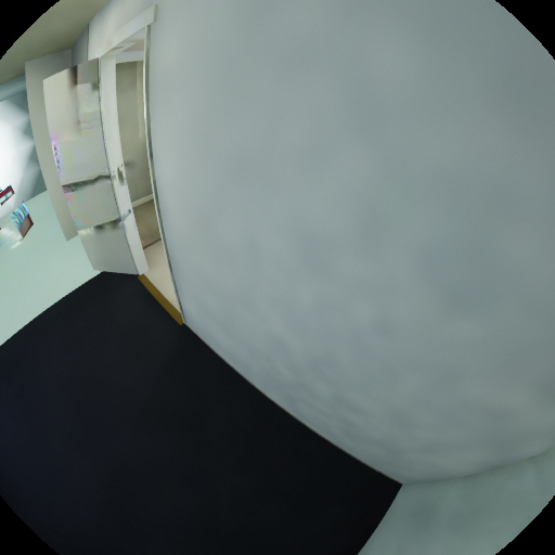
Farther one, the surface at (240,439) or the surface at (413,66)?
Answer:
the surface at (240,439)
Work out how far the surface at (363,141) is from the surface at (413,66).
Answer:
19.3 centimetres
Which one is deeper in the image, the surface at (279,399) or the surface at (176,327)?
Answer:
the surface at (176,327)
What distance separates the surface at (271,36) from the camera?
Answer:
37.0 centimetres
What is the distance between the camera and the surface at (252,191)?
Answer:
68.8 centimetres
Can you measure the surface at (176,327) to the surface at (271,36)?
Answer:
197.0 centimetres
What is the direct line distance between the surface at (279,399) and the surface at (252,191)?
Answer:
132.8 centimetres
